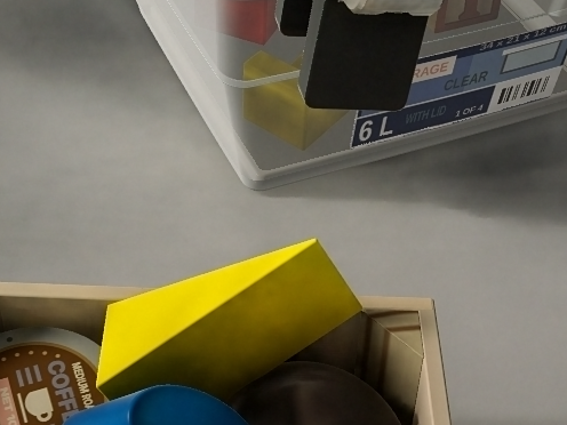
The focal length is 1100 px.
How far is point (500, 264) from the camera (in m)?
0.37
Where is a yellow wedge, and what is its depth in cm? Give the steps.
Pixel: (178, 331)
Edge pixels: (97, 375), (353, 292)
Size in the image = √((353 − 97)² + (375 − 292)²) = 269 px
True size ≈ 6.7 cm
Depth = focal length × true size ÷ size in the image = 1100 × 6.7 ÷ 269 = 27.4 cm
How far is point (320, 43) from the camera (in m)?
0.21
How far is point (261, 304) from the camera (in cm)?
26.8
